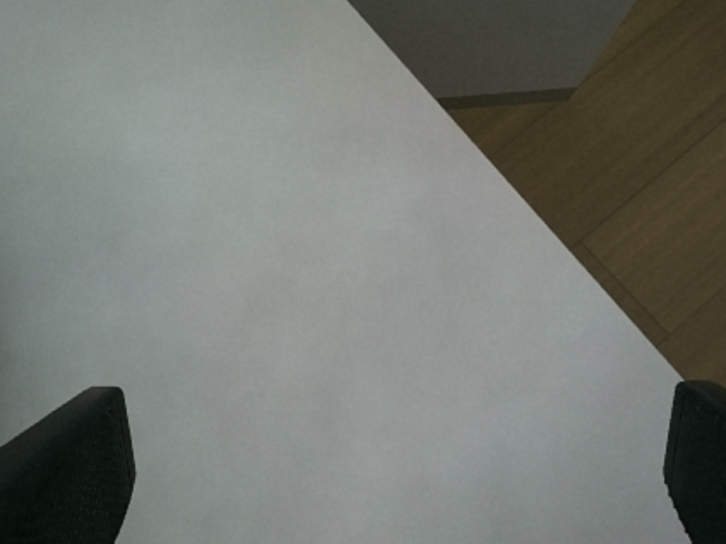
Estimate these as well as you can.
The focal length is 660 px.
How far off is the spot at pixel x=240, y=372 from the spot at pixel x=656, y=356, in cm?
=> 22.4 centimeters.
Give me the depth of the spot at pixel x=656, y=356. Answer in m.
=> 0.359 meters.
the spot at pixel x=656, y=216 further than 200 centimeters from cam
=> No.
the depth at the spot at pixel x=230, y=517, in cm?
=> 34.3 centimeters.
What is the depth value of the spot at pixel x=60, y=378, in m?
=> 0.360 meters.
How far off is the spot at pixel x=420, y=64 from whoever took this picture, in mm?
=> 1040 millimeters.
